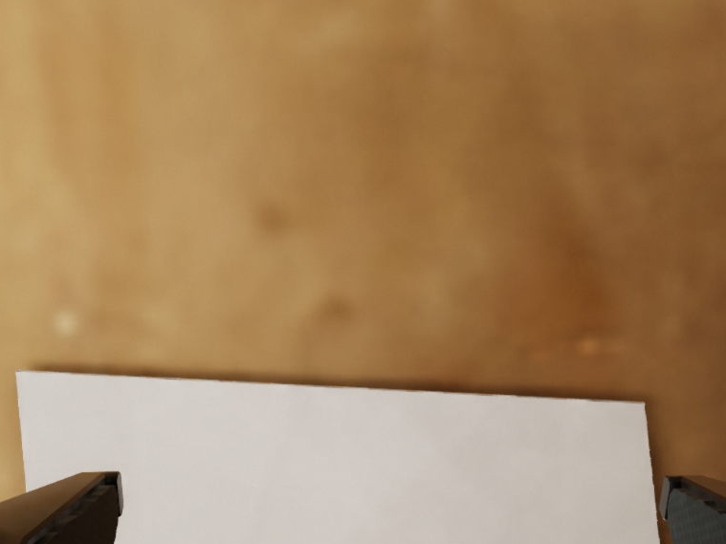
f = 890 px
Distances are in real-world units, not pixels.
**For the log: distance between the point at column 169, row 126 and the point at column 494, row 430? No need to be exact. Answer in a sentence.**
Taking depth into account, the point at column 169, row 126 and the point at column 494, row 430 are 4 in apart.

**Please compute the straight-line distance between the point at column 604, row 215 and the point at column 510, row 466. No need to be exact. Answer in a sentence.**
A string stretched from the point at column 604, row 215 to the point at column 510, row 466 would measure 2 in.

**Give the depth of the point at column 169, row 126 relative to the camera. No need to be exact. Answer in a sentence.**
The range from the camera to the point at column 169, row 126 is 7 in.

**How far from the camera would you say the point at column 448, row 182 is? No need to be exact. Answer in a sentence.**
In camera coordinates, the point at column 448, row 182 has a depth of 7 in.

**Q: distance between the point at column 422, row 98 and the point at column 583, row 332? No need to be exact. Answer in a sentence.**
The direct distance between the point at column 422, row 98 and the point at column 583, row 332 works out to 2 in.

